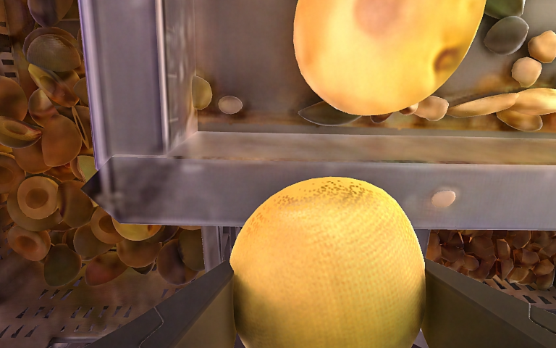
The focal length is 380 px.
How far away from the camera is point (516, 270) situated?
44.6 cm

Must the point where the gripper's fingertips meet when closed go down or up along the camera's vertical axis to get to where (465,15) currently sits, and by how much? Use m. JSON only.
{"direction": "up", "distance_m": 0.087}

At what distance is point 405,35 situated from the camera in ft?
0.455

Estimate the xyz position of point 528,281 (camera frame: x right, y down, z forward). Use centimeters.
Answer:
(29.9, 12.9, 45.1)

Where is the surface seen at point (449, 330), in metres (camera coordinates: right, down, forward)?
(0.038, 0.035, 0.084)

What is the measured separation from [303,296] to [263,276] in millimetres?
11

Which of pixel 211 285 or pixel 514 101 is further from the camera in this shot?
pixel 514 101

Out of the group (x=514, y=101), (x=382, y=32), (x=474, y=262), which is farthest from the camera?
(x=474, y=262)

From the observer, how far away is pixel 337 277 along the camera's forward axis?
0.267 feet

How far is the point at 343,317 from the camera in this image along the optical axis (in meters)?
0.080

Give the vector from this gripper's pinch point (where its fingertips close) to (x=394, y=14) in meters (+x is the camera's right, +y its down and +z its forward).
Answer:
(0.030, -0.089, 0.029)

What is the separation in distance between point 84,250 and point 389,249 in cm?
52.8

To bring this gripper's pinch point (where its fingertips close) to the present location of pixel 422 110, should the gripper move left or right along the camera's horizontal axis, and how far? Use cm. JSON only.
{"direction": "right", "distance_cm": 5.5}

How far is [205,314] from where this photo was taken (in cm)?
7.5

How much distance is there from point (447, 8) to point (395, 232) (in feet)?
0.303

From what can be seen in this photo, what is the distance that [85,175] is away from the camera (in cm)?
43.4

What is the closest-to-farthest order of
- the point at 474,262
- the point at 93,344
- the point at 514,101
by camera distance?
the point at 93,344 < the point at 514,101 < the point at 474,262

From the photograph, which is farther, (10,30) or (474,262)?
(10,30)

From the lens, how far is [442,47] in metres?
0.139

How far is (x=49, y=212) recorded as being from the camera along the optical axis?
47.3 cm

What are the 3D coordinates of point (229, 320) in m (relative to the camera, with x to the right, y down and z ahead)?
(-0.012, 0.035, 0.092)

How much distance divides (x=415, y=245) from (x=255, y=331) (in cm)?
4.4

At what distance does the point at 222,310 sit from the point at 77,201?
1.495ft

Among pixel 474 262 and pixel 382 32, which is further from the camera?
pixel 474 262

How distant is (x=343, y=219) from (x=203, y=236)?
289mm

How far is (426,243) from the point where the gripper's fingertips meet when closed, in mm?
256

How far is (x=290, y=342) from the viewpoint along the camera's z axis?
8.4 cm
